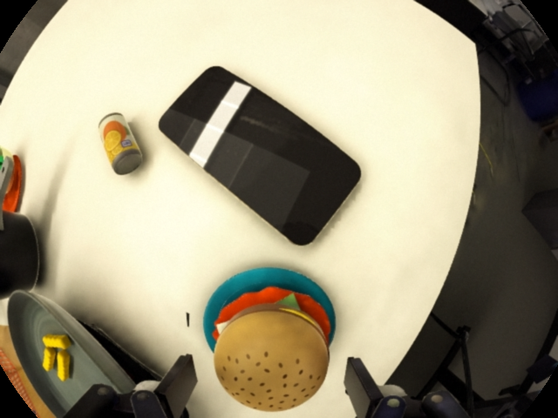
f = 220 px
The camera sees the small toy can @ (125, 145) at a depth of 5 inches.
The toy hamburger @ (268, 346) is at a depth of 4 inches.
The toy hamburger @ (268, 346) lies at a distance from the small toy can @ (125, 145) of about 7 inches.
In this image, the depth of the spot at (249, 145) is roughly 6 inches.
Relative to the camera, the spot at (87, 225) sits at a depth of 6 inches.
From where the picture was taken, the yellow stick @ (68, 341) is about 4 inches away.
